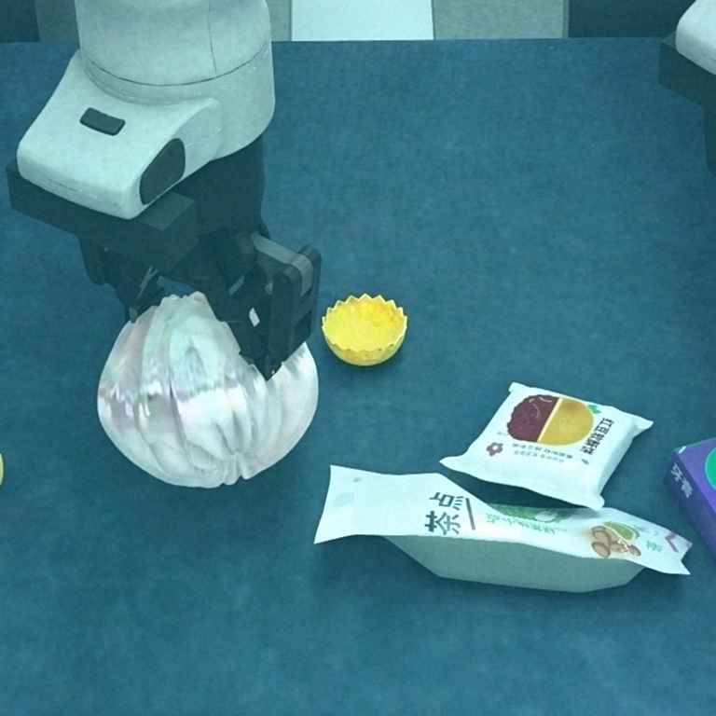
depth to the yellow scalloped cup	5.0 feet
distance from camera to the white ruffled ball at 204,425	4.3 feet
measured depth of the large white snack bag at 515,532	4.3 feet
